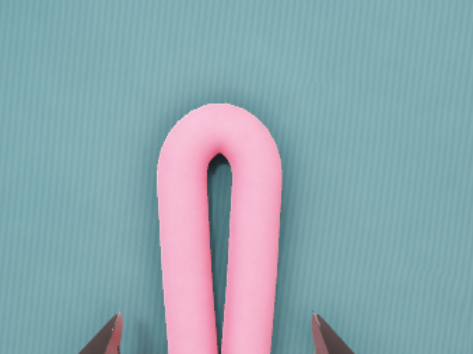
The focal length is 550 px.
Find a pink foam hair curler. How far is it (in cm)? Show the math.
Position in the image: (191, 151)
Edges: (164, 285), (275, 285)
Size in the image = 275 - 164 = 111 px
Real size: about 3.7 cm
Distance = focal length * real size / size in the image = 550 * 3.7 / 111 = 18.3 cm
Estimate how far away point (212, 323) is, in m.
0.185
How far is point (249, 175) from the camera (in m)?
0.179
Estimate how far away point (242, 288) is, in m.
0.181
